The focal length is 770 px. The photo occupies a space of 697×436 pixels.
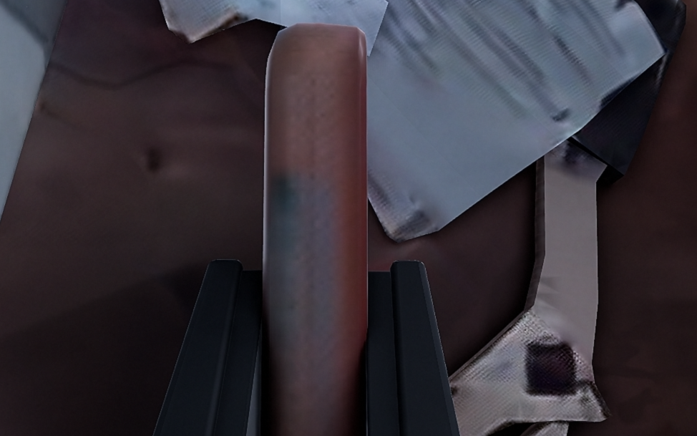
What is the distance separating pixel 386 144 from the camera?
10.58 inches

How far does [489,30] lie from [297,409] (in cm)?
22.4

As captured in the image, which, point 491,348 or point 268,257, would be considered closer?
point 268,257

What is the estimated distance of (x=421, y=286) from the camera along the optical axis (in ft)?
0.29

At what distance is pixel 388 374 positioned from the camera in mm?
79

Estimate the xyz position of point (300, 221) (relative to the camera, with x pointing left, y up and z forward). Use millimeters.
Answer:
(5, 0, 84)

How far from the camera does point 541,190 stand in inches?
10.56

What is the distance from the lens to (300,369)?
82 mm

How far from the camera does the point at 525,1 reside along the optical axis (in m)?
0.28

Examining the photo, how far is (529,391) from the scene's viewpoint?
0.24 meters

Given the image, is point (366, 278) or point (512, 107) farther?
point (512, 107)

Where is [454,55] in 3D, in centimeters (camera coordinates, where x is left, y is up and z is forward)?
(-3.8, 5.9, 27.7)

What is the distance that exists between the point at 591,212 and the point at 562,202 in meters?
0.01

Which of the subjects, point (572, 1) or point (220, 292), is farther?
point (572, 1)

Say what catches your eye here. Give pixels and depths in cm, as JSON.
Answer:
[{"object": "smartphone", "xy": [298, 172], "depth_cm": 8.5}]

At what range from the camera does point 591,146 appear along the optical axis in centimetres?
26.9

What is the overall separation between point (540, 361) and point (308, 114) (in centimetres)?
18.2

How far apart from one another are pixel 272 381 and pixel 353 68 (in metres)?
0.04
